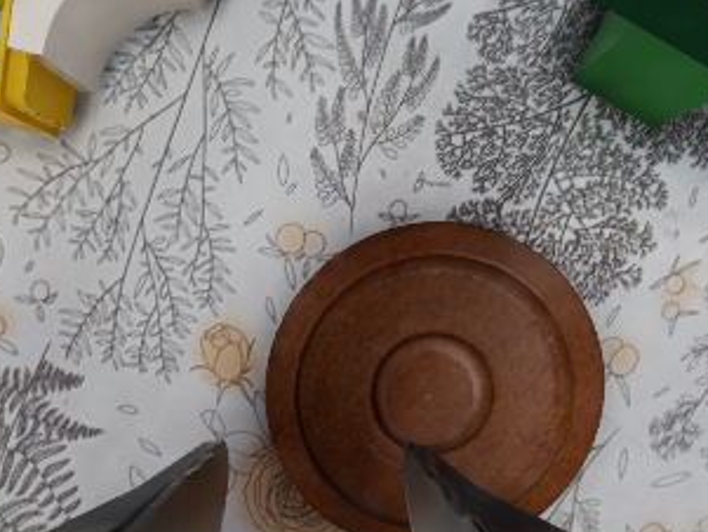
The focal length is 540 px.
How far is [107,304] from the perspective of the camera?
0.180 metres

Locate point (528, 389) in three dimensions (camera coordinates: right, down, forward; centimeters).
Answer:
(5.7, 4.3, 17.4)

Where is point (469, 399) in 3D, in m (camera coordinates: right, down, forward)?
(0.038, 0.046, 0.176)

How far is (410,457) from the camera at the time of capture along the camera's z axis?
13.0cm

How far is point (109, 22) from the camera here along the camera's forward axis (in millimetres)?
171

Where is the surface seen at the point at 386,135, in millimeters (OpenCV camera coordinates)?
(10, -39, 185)

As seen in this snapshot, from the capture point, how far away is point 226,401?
18.1 centimetres

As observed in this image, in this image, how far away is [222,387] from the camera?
18.1 cm

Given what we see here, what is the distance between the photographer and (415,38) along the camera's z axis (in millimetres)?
186

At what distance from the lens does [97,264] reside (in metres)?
0.180

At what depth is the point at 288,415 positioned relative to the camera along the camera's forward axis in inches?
6.63

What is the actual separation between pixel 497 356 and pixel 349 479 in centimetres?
6.3

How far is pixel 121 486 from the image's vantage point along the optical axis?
178 millimetres

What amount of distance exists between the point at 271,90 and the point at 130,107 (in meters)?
0.046
